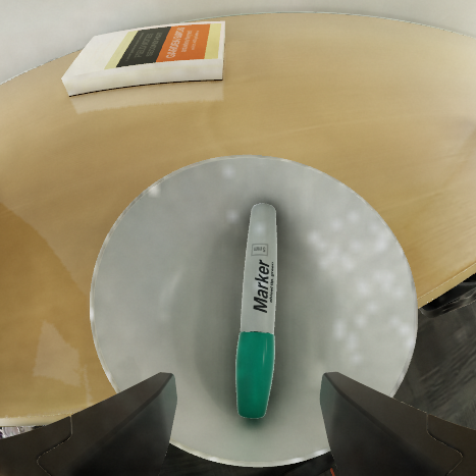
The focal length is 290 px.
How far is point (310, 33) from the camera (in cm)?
41.0
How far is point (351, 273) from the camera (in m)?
0.185
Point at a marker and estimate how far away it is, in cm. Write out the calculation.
Location: (264, 247)
Endpoints: (244, 267), (277, 269)
Span in pixels = sqrt((277 - 244)^2 + (269 - 267)^2) = 33 px
Real span: about 2.0 cm
Depth = focal length * real span / span in pixels = 290 * 2.0 / 33 = 17.6 cm
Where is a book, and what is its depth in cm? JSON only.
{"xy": [168, 43], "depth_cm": 31.8}
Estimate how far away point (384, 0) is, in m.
0.469
